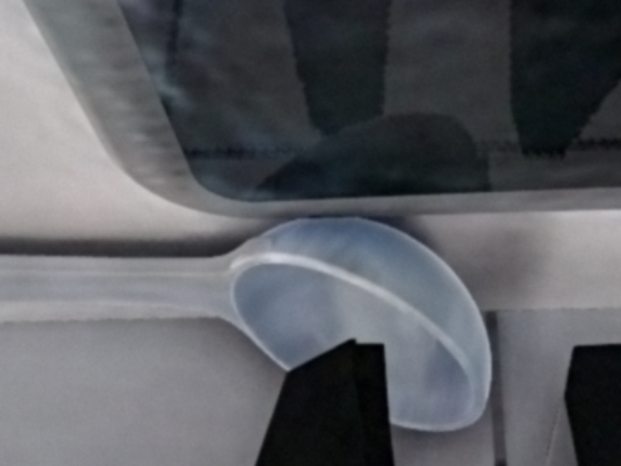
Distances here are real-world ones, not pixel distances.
The distance from the point at (9, 170) to the point at (166, 433) is 48 millimeters.
The point at (498, 317) appears at a camera distance of 152 millimeters.
The camera sees the point at (270, 75) at a depth of 94 millimeters.
Seen from the camera, the point at (414, 145) lies at a depth of 104 millimeters.
The distance between the camera and the point at (347, 381) comes out to 107 millimeters.
Given the point at (166, 433) and the point at (478, 393), the farther one from the lens is the point at (166, 433).
